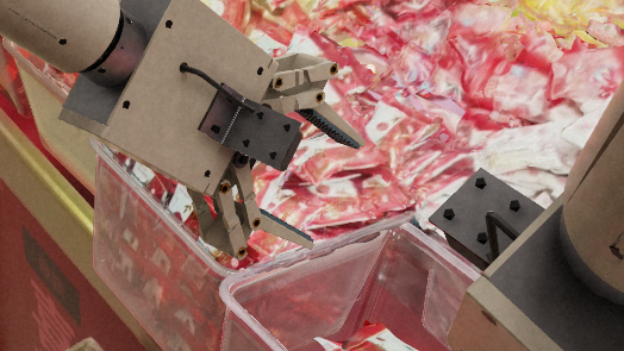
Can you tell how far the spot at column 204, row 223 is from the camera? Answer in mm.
527 mm.
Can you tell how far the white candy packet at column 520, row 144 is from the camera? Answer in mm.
754 mm.
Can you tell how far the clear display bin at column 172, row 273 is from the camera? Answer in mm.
677 mm.
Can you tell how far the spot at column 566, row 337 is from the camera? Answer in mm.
224 mm.
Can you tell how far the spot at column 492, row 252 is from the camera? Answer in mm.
283 mm.
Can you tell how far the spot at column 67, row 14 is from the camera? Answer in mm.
387 mm.
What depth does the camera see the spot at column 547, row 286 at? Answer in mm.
229 mm.
